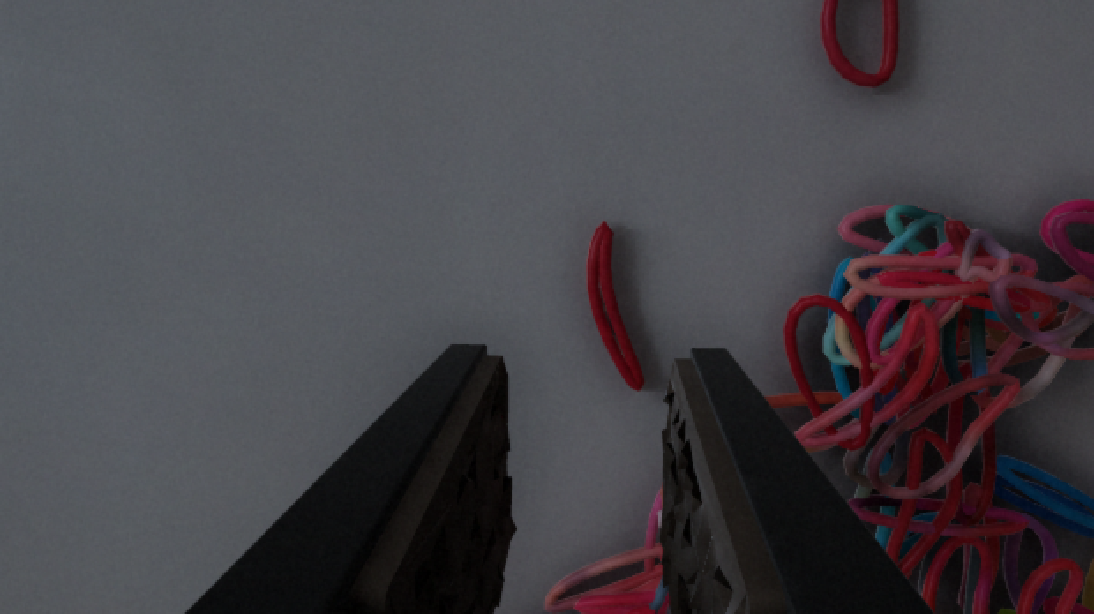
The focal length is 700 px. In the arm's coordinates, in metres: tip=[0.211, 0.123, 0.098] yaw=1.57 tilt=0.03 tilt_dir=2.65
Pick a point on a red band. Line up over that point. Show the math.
Red band: pixel (888, 67)
Where the gripper would land: (589, 374)
Error right in the picture: about 0.041 m
Error up in the picture: about 0.046 m
Picture right, in the arm's axes = (cos(yaw), sin(yaw)) = (cos(1.57), sin(1.57)) = (0.001, 1.000)
Picture up, in the arm's axes = (-sin(yaw), cos(yaw)) = (-1.000, 0.001)
Move = error right * picture right + error up * picture up = 0.041 * (0.001, 1.000) + 0.046 * (-1.000, 0.001) = (-0.046, 0.041) m
Goal = tip + move = (0.211, 0.123) + (-0.046, 0.041) = (0.165, 0.164) m
Distance to move = sqrt((-0.046)^2 + 0.041^2) = 0.062 m
Already lined up (within 0.02 m)? 0.062 >= 0.02, so no
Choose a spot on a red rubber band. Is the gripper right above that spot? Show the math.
Red rubber band: pixel (600, 237)
Where the gripper would land: (589, 374)
Error right in the picture: about 0.001 m
Error up in the picture: about 0.022 m
Picture right, in the arm's axes = (cos(yaw), sin(yaw)) = (cos(1.57), sin(1.57)) = (0.001, 1.000)
Picture up, in the arm's axes = (-sin(yaw), cos(yaw)) = (-1.000, 0.001)
Move = error right * picture right + error up * picture up = 0.001 * (0.001, 1.000) + 0.022 * (-1.000, 0.001) = (-0.022, 0.001) m
Goal = tip + move = (0.211, 0.123) + (-0.022, 0.001) = (0.189, 0.124) m
Distance to move = sqrt((-0.022)^2 + 0.001^2) = 0.022 m
Lined up (within 0.02 m)? 0.022 >= 0.02, so no
